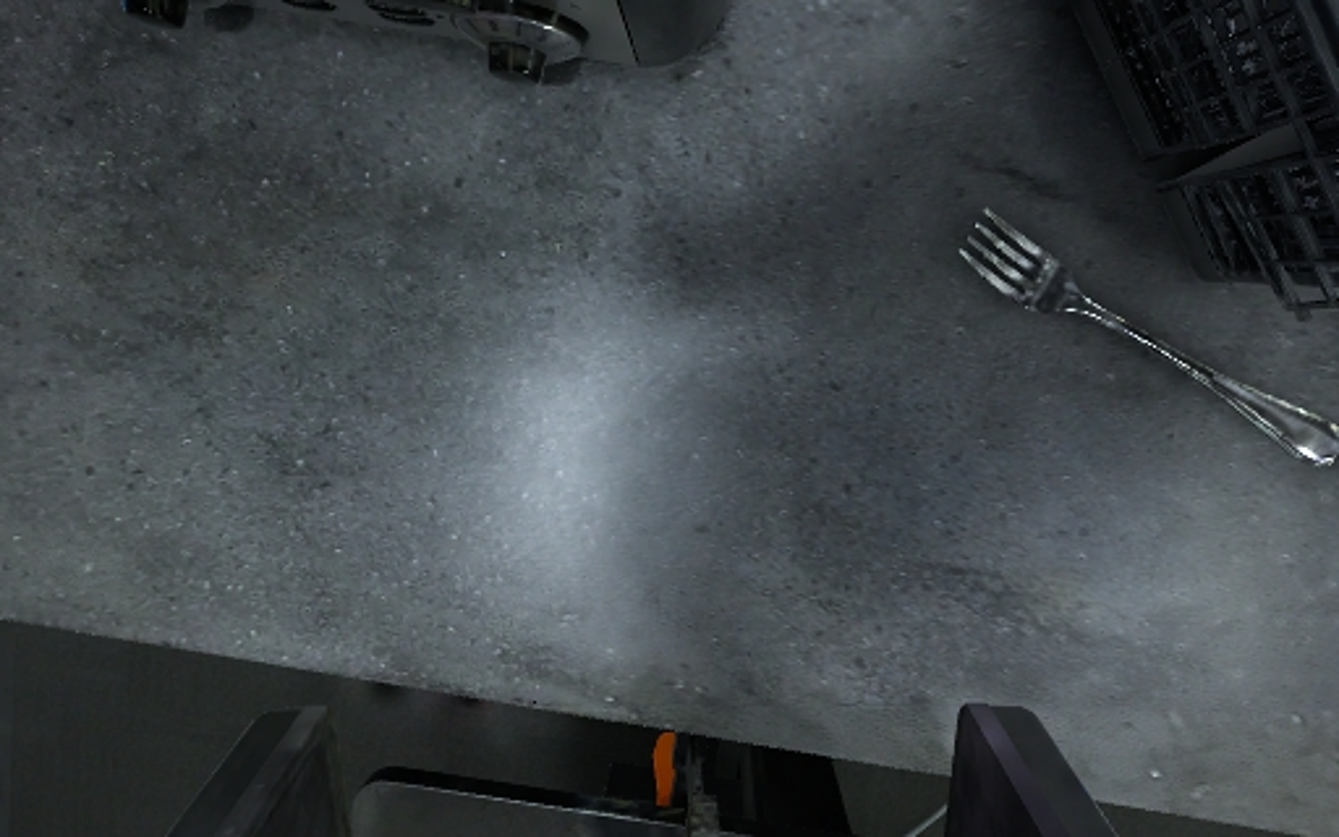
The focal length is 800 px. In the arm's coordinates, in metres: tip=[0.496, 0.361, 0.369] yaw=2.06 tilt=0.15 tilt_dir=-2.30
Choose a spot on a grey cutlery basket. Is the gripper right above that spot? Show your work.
Grey cutlery basket: pixel (1285, 155)
Where the gripper would land: (696, 420)
Gap right in the image ≈ 0.193 m
Gap up in the image ≈ 0.099 m
Image right, in the arm's axes = (cos(yaw), sin(yaw)) = (cos(2.06), sin(2.06)) = (-0.470, 0.883)
Image up, in the arm's axes = (-sin(yaw), cos(yaw)) = (-0.883, -0.470)
Move = gap right × image right + gap up × image up = 0.193 × (-0.470, 0.883) + 0.099 × (-0.883, -0.470) = (-0.178, 0.124) m
Target = tip + move = (0.496, 0.361) + (-0.178, 0.124) = (0.318, 0.485) m
Distance to move = √((-0.178)² + 0.124²) = 0.217 m
Lined up (within 0.02 m)? 0.217 ≥ 0.02, so no
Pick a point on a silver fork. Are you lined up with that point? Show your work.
Silver fork: pixel (1063, 291)
Where the gripper would land: (696, 420)
Gap right in the image ≈ 0.157 m
Gap up in the image ≈ 0.057 m
Image right, in the arm's axes = (cos(yaw), sin(yaw)) = (cos(2.06), sin(2.06)) = (-0.470, 0.883)
Image up, in the arm's axes = (-sin(yaw), cos(yaw)) = (-0.883, -0.470)
Move = gap right × image right + gap up × image up = 0.157 × (-0.470, 0.883) + 0.057 × (-0.883, -0.470) = (-0.124, 0.112) m
Target = tip + move = (0.496, 0.361) + (-0.124, 0.112) = (0.372, 0.473) m
Distance to move = √((-0.124)² + 0.112²) = 0.167 m
Lined up (within 0.02 m)? 0.167 ≥ 0.02, so no
